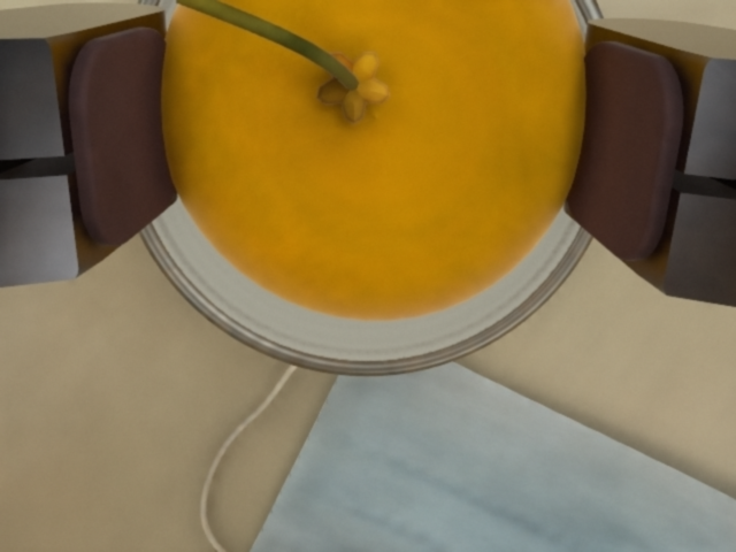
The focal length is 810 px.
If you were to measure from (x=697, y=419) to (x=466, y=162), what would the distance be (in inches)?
7.09

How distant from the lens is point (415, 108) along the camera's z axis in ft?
0.383

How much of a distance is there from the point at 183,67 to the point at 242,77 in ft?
0.040

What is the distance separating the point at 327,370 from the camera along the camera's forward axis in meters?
0.187

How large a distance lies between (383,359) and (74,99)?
10.1 cm

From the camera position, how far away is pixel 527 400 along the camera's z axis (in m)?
0.254

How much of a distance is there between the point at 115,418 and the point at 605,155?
0.187 metres

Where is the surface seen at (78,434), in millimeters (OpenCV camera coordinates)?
(-92, 50, 259)

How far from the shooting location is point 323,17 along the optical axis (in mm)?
113

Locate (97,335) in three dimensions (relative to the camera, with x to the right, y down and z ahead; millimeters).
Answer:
(-84, 18, 251)

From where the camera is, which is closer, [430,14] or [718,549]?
[430,14]

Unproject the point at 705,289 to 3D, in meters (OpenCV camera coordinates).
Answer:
(0.047, 0.002, 0.113)

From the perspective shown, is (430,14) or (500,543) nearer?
(430,14)

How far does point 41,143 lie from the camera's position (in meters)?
0.106

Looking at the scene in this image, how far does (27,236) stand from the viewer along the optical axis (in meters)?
0.110

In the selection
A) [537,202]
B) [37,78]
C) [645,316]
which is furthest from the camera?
[645,316]

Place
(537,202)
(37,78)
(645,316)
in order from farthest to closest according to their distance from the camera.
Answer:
1. (645,316)
2. (537,202)
3. (37,78)

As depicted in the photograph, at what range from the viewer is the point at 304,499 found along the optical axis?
0.861 feet

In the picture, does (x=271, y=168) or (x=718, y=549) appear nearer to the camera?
(x=271, y=168)

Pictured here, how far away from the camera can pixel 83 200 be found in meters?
0.112

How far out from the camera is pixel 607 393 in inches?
10.16

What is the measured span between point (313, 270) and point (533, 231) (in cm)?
3.6

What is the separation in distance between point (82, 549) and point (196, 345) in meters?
0.081
